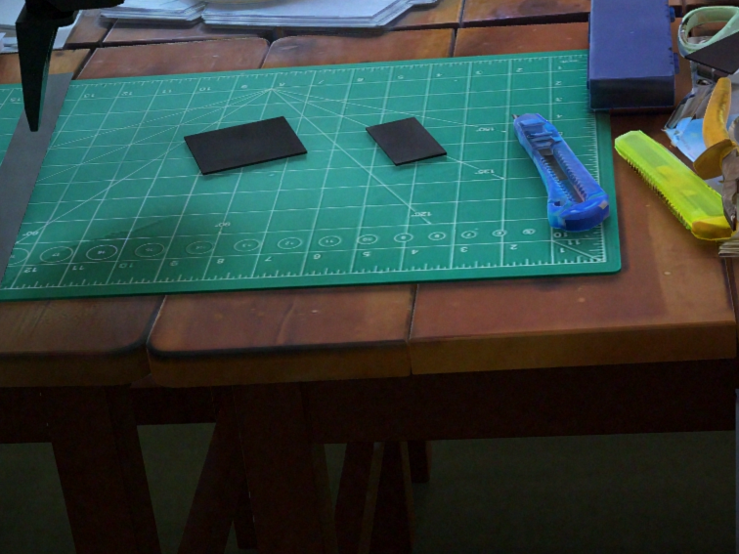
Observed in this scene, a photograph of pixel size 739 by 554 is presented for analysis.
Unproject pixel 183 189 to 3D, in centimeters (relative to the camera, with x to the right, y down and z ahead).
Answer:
(-10.6, -5.0, 98.8)

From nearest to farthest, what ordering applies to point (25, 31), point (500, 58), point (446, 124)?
point (25, 31), point (446, 124), point (500, 58)

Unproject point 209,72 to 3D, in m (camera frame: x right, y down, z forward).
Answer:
(-0.106, -0.135, 1.145)

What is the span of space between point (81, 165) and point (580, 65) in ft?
1.04

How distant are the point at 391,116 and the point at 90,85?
8.75 inches

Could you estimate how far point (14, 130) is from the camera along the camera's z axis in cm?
109.1

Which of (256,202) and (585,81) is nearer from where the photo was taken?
(256,202)

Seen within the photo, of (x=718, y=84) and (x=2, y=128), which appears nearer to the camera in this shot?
(x=718, y=84)

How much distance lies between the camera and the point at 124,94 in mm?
1127

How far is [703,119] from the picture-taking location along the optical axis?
39.21 inches

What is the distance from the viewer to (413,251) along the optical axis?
89.3 centimetres

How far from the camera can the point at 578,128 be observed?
100.7 cm

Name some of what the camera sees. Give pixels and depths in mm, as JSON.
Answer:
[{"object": "dark blue pencil case", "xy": [620, 22], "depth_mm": 1093}, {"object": "black rectangular sheet", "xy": [265, 136], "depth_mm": 1036}, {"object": "blue utility knife", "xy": [556, 170], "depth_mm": 945}, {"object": "yellow handled pliers", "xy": [729, 164], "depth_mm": 898}, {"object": "yellow green plastic case", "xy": [673, 192], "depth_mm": 904}]

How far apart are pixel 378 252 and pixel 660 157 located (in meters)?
0.17

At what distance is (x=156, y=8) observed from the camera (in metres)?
1.25

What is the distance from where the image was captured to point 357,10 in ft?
3.96

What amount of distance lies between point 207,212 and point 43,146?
15.6 centimetres

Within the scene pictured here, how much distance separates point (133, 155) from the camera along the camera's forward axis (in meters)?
1.04
